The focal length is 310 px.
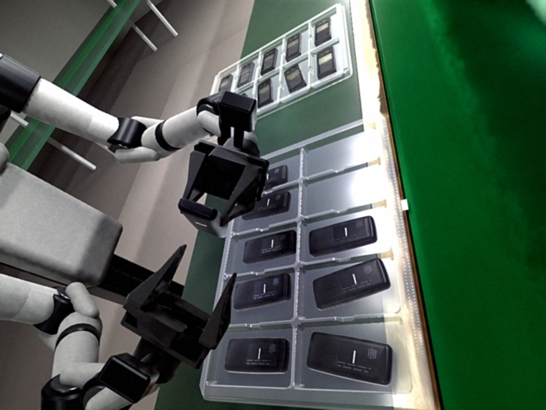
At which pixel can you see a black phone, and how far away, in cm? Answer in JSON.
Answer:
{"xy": [258, 249], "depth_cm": 56.0}

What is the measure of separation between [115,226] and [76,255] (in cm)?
11.8

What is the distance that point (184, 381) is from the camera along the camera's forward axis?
52.1 cm

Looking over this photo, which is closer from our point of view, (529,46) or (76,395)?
(76,395)

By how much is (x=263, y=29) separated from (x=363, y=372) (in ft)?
3.64

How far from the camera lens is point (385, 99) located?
0.61 meters

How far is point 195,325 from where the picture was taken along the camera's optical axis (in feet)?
1.29

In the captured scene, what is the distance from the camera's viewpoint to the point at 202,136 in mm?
588

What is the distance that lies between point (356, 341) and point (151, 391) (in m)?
0.25

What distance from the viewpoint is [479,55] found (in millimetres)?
545

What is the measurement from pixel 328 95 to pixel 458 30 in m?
0.27

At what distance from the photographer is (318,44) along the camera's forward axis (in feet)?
2.73

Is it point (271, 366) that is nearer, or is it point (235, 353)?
point (271, 366)

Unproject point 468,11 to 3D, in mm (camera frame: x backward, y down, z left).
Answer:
(-615, -380, -385)

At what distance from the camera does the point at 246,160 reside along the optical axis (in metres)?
0.41

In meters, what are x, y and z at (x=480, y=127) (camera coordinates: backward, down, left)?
(-0.475, -0.118, -0.315)

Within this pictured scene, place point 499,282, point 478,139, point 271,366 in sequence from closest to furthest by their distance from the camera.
point 499,282 < point 271,366 < point 478,139

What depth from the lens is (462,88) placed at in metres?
0.53
